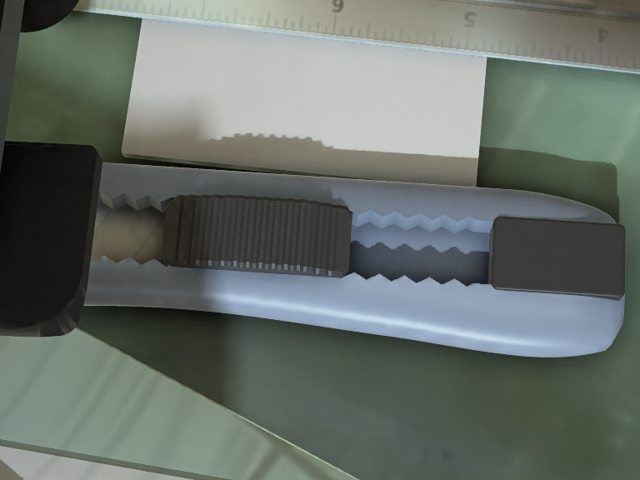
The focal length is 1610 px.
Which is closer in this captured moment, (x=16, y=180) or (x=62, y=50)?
(x=16, y=180)

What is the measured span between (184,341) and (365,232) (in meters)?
0.038

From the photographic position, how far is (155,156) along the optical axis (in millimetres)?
299

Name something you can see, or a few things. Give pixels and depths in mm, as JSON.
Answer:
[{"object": "utility knife", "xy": [294, 251], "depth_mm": 281}, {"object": "white card", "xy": [322, 120], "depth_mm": 301}]

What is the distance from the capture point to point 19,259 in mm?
166

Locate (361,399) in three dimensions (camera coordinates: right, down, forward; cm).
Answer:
(0.7, 2.8, 28.7)

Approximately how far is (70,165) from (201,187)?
0.392ft

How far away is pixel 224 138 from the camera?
0.984ft

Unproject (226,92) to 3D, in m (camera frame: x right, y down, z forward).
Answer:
(-0.018, -0.028, 0.303)

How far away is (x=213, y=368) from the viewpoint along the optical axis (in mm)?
288

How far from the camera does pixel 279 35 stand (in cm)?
30.7

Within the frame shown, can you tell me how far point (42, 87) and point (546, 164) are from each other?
0.315 ft

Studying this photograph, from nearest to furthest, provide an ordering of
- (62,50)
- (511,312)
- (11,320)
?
1. (11,320)
2. (511,312)
3. (62,50)

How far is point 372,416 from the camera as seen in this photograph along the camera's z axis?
11.25 inches

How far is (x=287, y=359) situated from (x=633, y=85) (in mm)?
85

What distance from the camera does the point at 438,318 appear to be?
0.924ft

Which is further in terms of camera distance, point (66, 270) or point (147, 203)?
point (147, 203)

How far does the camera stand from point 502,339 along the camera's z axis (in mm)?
281
